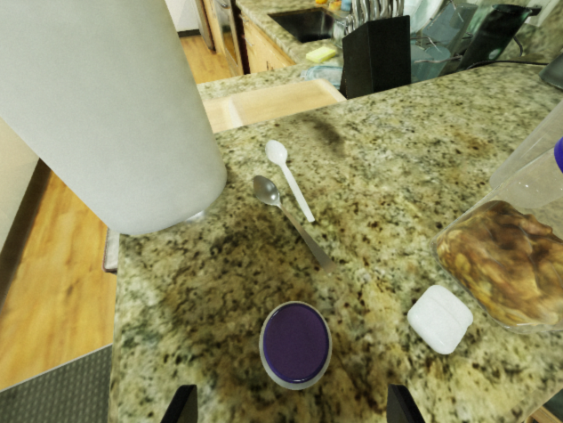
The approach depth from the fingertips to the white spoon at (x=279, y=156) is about 11 inches.
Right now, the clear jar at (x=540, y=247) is 8 inches from the gripper tips.
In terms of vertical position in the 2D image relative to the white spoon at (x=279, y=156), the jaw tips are further down.
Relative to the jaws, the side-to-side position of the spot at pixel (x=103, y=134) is 6 inches to the left.
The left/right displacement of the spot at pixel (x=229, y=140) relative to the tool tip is 5 inches to the left.
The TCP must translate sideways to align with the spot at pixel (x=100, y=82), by 5 inches to the left.
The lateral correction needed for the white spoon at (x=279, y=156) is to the left.
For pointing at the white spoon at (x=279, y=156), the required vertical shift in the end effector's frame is up.
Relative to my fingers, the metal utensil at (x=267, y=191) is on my left.
